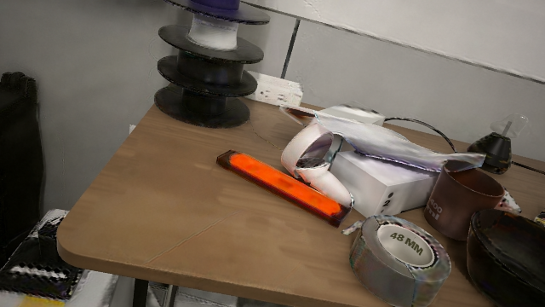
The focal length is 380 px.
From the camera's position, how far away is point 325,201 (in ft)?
1.894

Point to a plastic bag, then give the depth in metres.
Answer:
(380, 145), 0.653 metres

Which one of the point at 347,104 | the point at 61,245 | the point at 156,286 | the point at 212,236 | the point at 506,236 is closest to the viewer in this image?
the point at 61,245

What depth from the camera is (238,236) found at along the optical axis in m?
0.488

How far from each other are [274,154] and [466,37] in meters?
0.582

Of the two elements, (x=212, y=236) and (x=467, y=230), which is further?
(x=467, y=230)

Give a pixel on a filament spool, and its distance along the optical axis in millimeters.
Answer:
(199, 38), 689 millimeters

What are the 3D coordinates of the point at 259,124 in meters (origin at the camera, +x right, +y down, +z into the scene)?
(-0.027, -0.059, 0.792)

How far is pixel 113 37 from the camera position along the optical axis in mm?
933

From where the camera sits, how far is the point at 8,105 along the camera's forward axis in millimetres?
893

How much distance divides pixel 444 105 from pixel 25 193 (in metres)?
1.141

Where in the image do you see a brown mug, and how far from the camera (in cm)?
(465, 196), 56.4 cm

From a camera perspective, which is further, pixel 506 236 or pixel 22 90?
pixel 22 90

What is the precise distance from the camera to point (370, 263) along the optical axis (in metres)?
0.453

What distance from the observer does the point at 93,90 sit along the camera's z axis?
3.283ft

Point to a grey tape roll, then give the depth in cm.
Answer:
[392,262], 44.3 cm

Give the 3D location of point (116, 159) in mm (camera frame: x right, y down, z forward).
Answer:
(-231, 8, 567)

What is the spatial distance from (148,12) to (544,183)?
3.342 ft

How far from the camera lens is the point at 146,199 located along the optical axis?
0.506 metres

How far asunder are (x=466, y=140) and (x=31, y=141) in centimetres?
117.0

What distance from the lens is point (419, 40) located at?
0.923 meters
